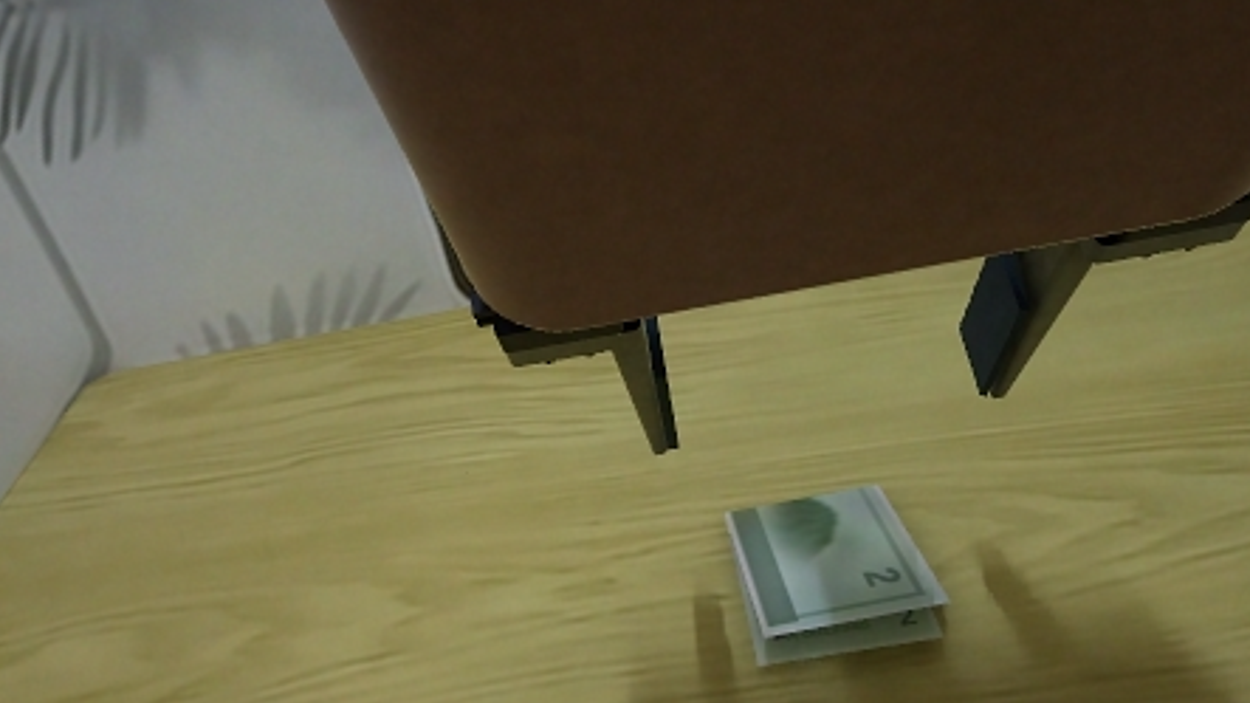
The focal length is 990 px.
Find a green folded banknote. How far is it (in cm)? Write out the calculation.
Location: (833, 591)
Opposite edges: (742, 591), (922, 558)
Apparent span = √((922 - 742)² + (591 - 558)²) = 183 px
Physical span ≈ 5.5 cm
Depth = focal length × physical span / apparent span = 990 × 5.5 / 183 = 29.8 cm
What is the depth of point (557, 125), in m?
0.127
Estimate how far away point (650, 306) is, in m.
0.172
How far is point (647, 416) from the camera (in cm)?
23.8
